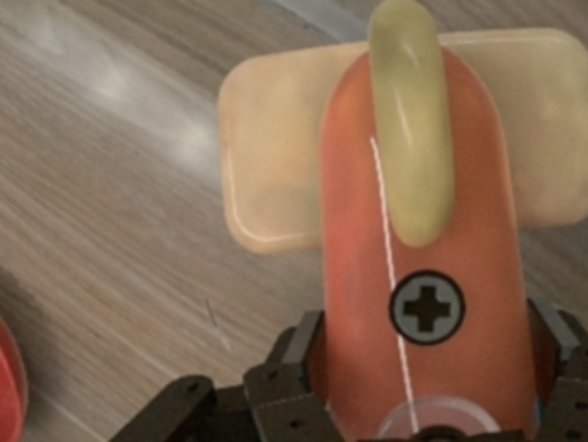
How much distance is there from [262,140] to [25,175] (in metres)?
0.266

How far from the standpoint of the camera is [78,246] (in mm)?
336

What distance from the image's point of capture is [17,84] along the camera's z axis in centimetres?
31.9

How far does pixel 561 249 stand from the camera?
10.75 inches

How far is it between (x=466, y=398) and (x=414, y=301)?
0.027 m

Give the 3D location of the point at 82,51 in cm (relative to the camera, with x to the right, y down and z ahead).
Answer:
(-14.3, -11.0, 30.4)

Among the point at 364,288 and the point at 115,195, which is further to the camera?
the point at 115,195

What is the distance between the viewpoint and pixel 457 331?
108 millimetres

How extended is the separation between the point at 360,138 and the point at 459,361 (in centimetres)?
5.6

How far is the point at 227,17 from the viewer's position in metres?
0.281

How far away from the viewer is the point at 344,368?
4.84 inches

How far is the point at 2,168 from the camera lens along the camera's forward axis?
1.103ft

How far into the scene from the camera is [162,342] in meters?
0.340

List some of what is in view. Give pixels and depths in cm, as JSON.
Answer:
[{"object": "toy airplane", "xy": [488, 142], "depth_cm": 11.1}]

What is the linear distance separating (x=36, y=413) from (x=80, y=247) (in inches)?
6.91

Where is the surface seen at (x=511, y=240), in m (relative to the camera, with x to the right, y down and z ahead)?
(0.053, 0.005, 0.115)
